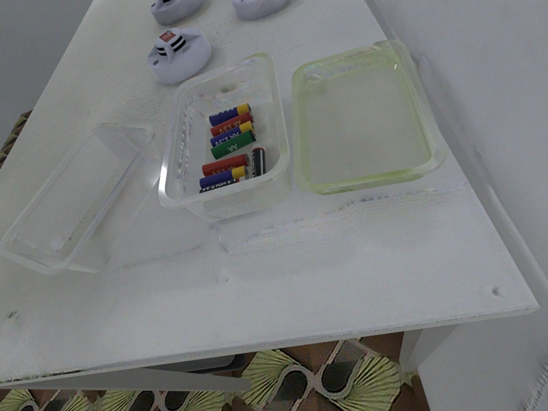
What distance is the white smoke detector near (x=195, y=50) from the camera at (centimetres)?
about 42.2 centimetres
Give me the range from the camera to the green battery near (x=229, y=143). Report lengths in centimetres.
about 31.4 centimetres
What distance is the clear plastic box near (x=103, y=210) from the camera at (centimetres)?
about 27.2 centimetres
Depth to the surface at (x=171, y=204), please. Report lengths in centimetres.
about 24.2 centimetres
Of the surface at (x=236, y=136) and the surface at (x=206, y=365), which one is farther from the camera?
the surface at (x=206, y=365)
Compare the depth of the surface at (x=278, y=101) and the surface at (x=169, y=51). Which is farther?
the surface at (x=169, y=51)
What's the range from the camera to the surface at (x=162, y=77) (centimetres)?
about 43.9 centimetres
